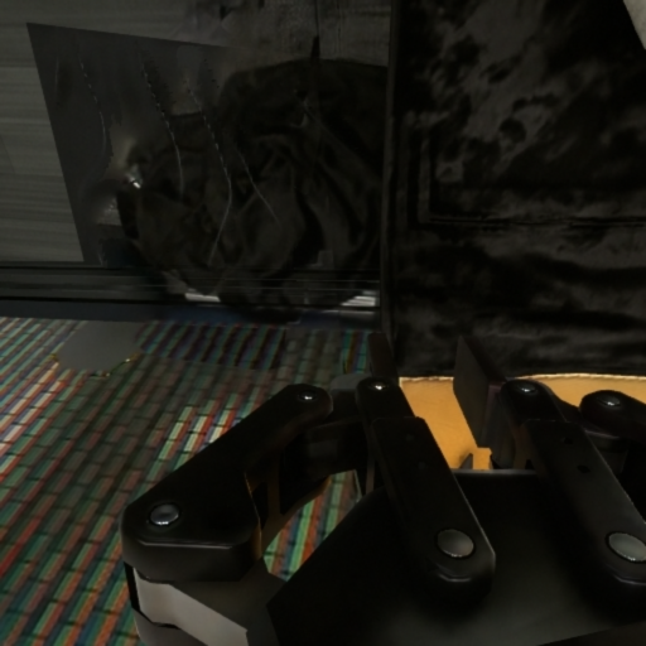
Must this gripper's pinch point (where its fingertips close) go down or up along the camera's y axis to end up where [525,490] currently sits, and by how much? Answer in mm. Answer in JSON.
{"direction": "down", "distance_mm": 19}

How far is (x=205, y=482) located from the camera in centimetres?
9.0

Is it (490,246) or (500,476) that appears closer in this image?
(500,476)

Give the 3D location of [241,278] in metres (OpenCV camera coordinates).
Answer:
(-0.204, -0.112, 1.224)

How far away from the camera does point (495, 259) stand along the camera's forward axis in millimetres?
206

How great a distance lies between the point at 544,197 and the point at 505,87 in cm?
4.1

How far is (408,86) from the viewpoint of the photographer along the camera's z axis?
0.174 meters

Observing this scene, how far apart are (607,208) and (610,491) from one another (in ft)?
0.424

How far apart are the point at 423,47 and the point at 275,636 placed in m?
0.174

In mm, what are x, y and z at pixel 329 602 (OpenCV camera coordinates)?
(1, 40, 70)

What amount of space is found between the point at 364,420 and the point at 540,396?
1.77 inches

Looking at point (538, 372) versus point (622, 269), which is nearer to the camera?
point (622, 269)

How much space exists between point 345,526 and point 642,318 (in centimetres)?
18.5

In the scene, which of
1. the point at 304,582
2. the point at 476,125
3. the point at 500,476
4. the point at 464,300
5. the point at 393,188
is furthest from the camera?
the point at 464,300

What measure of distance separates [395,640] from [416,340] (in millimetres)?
180

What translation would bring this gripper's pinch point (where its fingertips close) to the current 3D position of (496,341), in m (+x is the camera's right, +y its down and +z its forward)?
(0.047, -0.004, 0.057)

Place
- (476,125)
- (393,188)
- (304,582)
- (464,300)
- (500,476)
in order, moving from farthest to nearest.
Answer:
(464,300), (393,188), (476,125), (500,476), (304,582)

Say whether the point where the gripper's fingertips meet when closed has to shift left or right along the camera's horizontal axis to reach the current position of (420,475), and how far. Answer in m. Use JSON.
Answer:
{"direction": "left", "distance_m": 0.017}

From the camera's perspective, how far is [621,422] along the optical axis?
0.112 meters

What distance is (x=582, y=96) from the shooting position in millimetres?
164

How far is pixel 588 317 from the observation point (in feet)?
0.701

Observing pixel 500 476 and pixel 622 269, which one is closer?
pixel 500 476

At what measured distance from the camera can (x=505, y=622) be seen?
0.067 m

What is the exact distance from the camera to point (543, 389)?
0.125 metres

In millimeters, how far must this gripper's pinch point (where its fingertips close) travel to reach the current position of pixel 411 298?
58

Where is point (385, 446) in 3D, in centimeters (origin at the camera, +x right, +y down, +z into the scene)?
(1.2, 2.4, 9.5)

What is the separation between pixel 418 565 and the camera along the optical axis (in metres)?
0.071
